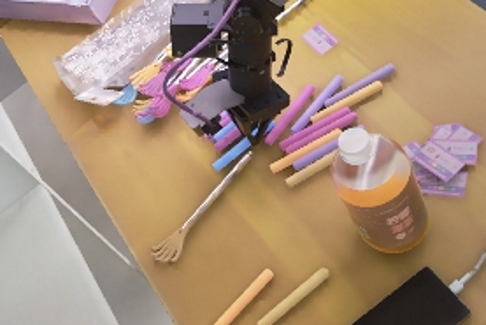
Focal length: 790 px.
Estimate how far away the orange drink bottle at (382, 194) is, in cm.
87.3
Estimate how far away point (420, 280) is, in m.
0.910
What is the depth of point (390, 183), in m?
0.835
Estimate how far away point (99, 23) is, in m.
1.421
